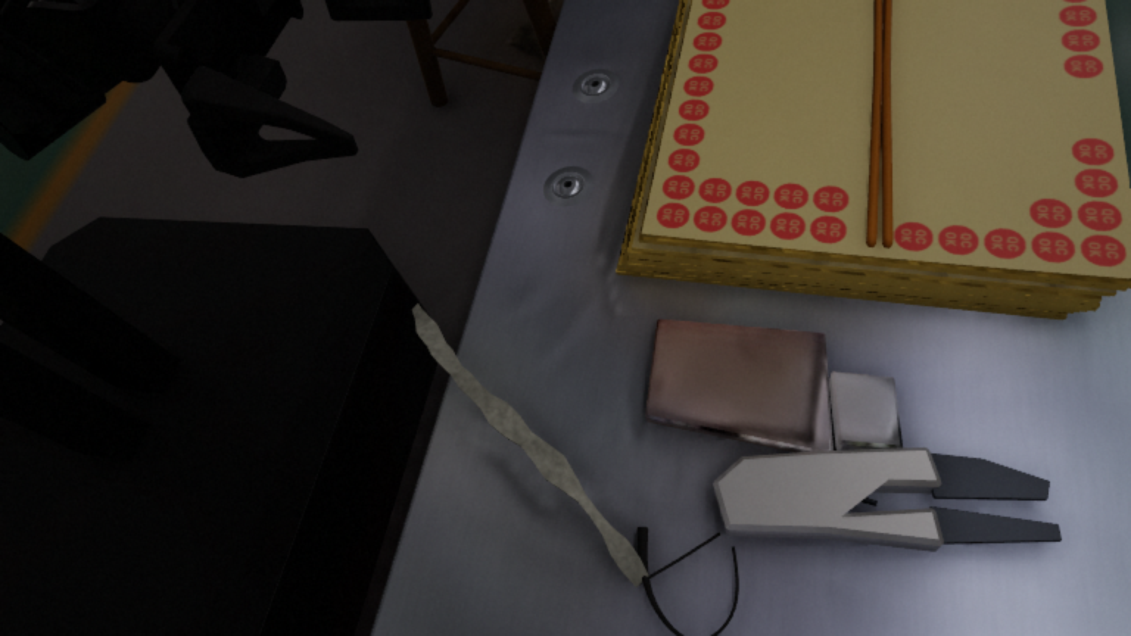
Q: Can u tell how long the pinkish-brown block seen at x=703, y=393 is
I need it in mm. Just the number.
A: 62
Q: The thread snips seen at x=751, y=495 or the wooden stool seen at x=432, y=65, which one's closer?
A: thread snips
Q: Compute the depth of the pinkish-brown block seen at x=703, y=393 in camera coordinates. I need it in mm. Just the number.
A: 266
